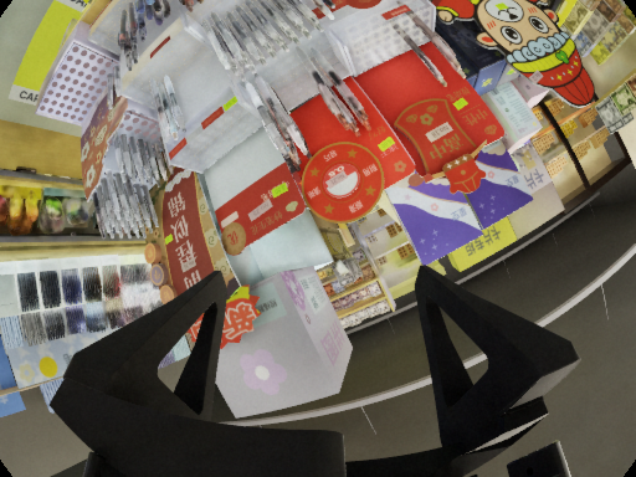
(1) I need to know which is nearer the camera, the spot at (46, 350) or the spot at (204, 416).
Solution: The nearer one is the spot at (204, 416).
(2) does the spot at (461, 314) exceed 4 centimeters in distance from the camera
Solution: yes
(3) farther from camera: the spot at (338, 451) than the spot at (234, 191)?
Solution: no
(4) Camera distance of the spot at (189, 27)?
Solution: Roughly 25.1 centimeters from the viewpoint.
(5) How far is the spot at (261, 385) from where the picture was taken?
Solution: 39.0 centimeters.
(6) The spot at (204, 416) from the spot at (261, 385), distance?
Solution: approx 35.6 centimeters
